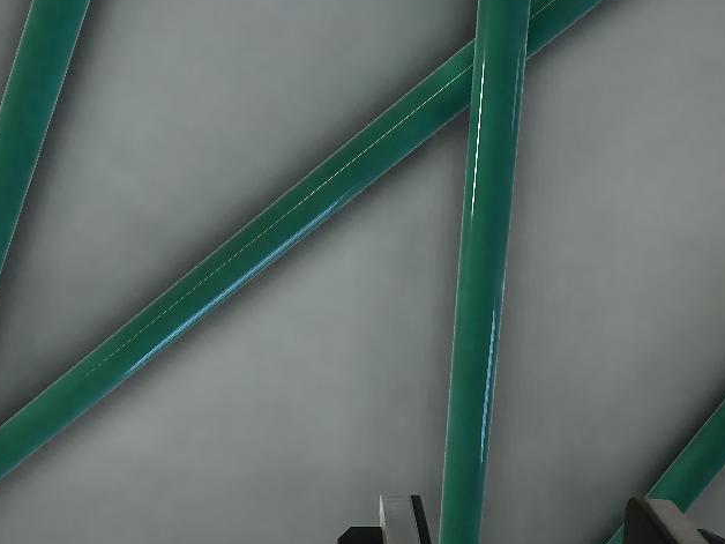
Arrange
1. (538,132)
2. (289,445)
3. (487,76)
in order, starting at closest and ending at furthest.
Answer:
(487,76) < (538,132) < (289,445)

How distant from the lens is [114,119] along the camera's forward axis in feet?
0.570

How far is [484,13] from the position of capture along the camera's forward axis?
153 millimetres

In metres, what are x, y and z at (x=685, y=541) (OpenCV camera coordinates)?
(0.046, 0.039, 0.143)

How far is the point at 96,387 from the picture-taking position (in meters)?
0.189

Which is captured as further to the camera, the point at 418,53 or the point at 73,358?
the point at 73,358

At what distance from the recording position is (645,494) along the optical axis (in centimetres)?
21.6

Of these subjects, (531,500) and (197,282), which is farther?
(531,500)

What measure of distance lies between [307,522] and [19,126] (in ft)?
0.347

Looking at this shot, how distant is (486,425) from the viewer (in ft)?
0.599

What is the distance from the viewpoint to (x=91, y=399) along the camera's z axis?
190mm

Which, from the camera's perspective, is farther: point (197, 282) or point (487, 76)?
point (197, 282)

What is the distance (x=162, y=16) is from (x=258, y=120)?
0.078 feet

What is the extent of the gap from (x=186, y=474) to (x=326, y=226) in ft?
0.213

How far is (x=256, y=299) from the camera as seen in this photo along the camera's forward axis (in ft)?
0.627

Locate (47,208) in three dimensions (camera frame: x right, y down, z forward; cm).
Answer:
(-5.8, -1.2, 18.1)

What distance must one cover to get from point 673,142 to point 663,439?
66mm

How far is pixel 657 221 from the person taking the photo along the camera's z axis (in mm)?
187

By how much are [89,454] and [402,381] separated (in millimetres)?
68

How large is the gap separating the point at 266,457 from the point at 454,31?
0.096 m

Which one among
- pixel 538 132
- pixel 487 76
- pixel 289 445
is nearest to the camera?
pixel 487 76

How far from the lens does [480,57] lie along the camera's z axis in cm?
15.5

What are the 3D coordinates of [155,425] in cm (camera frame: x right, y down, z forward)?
(-4.3, 3.2, 20.4)
